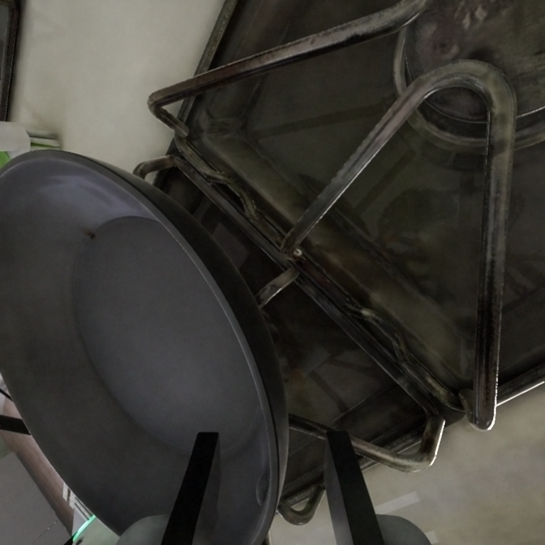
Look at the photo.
The spot at pixel (95,30) lies to the gripper's left.
To point right at the spot at pixel (174,71), I need to shift 58 millimeters to the left and 157 millimeters up.
The horizontal and vertical correction to target the spot at pixel (265,172) is 4 millimeters to the left and 100 millimeters up.
Measured in the wrist cam image, the spot at pixel (95,30)'s vertical distance from the end effector's aim line is 191 millimeters up.
The approach depth from the fingertips to the burner grate located at (432,425) is about 32 millimeters.
